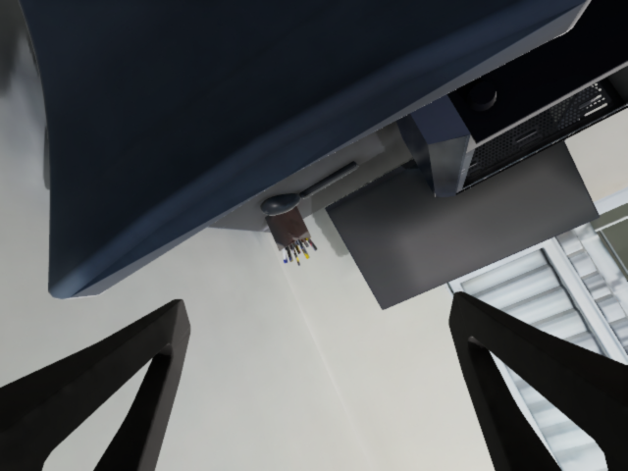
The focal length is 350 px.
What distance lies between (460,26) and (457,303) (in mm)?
191

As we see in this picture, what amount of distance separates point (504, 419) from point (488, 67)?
23.1 centimetres

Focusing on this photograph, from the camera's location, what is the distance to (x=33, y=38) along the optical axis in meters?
0.415

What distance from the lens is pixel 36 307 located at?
0.475m

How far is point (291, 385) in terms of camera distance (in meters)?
0.926

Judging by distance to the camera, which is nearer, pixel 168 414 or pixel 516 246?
pixel 168 414

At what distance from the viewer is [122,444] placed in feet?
0.299

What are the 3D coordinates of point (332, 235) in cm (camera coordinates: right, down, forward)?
(6.1, -0.2, 115.7)

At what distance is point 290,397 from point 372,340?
33.0 cm

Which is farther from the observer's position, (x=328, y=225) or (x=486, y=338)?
(x=328, y=225)

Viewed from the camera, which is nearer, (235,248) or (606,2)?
(606,2)

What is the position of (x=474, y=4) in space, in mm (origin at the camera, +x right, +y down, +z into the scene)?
(101, -146, 219)

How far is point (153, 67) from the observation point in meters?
0.337

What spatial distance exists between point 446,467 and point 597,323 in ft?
1.915

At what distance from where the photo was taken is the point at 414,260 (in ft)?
2.913

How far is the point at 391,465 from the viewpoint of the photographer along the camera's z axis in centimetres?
106.6

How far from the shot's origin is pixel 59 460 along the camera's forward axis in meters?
0.418
